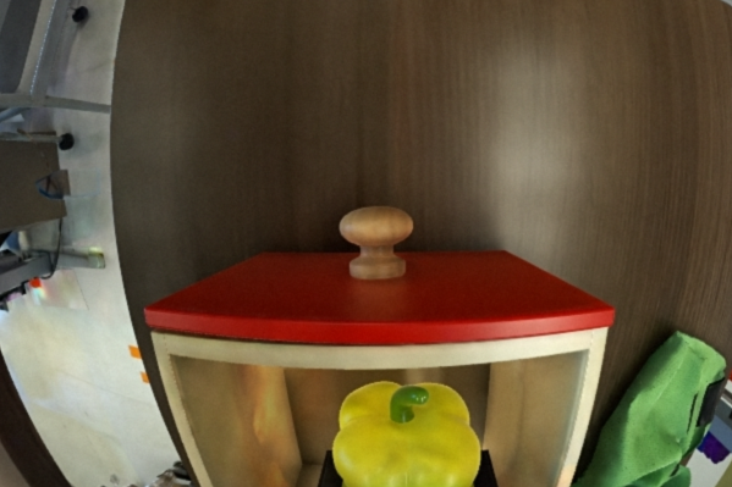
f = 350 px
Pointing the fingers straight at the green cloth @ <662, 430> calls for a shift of 19.3 cm to the right and 8.3 cm down.
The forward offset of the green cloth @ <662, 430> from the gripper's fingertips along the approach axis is 6.6 cm.
